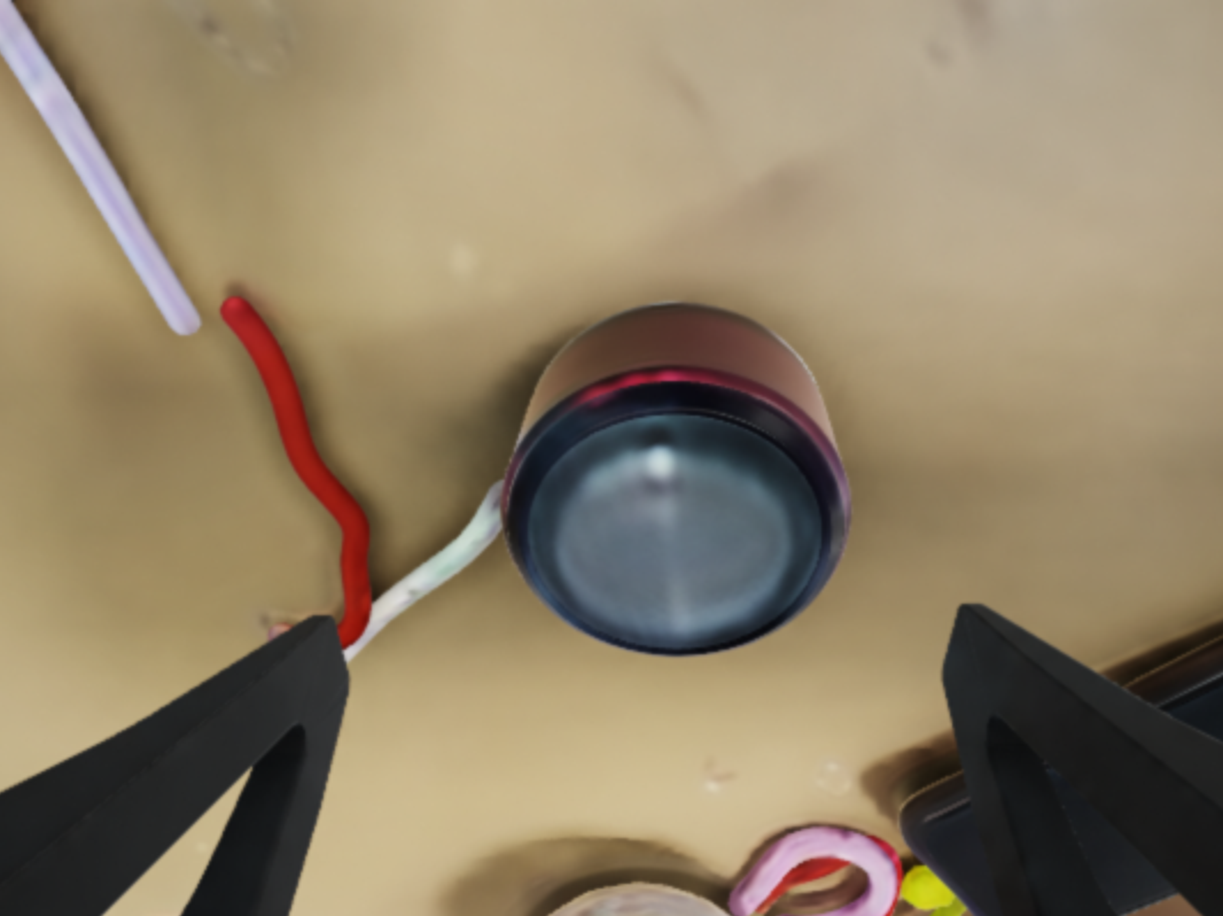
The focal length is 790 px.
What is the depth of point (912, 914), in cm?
27.8
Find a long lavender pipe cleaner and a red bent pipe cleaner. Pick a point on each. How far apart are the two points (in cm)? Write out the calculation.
Long lavender pipe cleaner: pixel (159, 276), depth ≈ 16.9 cm
Red bent pipe cleaner: pixel (349, 515), depth ≈ 19.5 cm
Difference in the image plane ≈ 6.1 cm
Depth difference = 19.5 - 16.9 = 2.6 cm
Distance = sqrt(difference in the image plane^2 + depth difference^2) = sqrt(6.1^2 + 2.6^2) = 6.6 cm
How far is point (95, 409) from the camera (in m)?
0.191
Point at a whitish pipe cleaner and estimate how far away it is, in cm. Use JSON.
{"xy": [471, 545], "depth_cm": 19.1}
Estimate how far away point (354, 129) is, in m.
0.156
